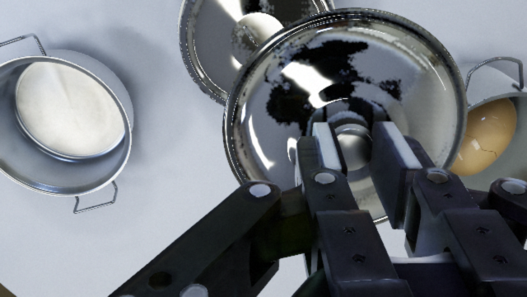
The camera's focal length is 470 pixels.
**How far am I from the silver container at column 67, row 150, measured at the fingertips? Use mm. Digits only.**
253

